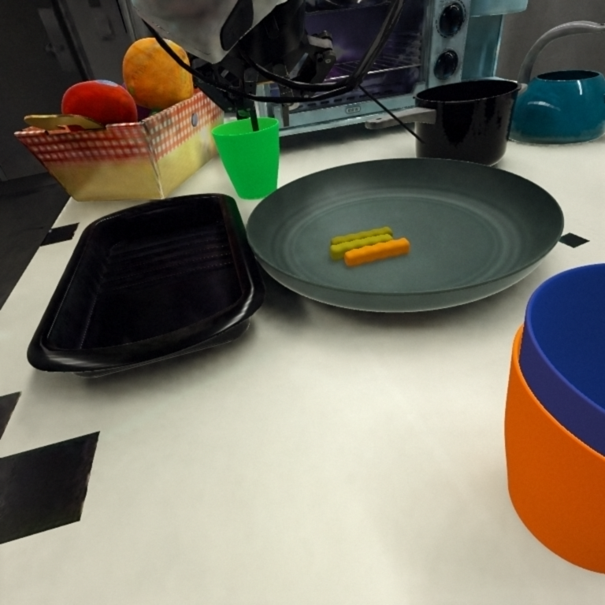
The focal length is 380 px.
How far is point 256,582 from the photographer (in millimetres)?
150

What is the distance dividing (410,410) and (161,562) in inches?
5.32

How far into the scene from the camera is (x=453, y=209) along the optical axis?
0.368 metres

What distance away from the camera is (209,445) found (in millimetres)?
202

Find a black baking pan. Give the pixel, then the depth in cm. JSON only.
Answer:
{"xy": [147, 313], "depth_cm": 29.9}

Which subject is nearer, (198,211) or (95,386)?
(95,386)

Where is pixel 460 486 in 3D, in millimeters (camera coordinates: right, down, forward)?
(71, 82, 170)

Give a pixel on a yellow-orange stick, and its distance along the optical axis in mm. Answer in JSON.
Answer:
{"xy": [353, 258], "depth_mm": 302}

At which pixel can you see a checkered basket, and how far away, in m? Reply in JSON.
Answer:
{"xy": [139, 165], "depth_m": 0.471}

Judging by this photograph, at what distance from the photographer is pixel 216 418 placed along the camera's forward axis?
0.706ft

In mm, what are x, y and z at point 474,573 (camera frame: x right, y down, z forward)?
(65, 103, 145)

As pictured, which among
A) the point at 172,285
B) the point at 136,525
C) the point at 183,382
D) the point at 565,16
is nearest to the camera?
the point at 136,525

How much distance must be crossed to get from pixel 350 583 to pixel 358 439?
62 millimetres

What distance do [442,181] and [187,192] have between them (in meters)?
0.327

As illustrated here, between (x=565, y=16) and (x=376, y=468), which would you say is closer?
(x=376, y=468)

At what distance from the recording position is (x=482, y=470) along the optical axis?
0.175m

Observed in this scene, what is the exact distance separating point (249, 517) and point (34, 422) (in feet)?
0.493

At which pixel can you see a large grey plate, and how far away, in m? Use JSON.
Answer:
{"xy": [450, 203], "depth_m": 0.379}

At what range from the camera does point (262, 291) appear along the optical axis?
257mm

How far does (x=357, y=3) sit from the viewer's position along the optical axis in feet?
1.551

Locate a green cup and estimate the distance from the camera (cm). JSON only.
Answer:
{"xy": [253, 176], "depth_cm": 44.3}

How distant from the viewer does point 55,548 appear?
6.66 inches
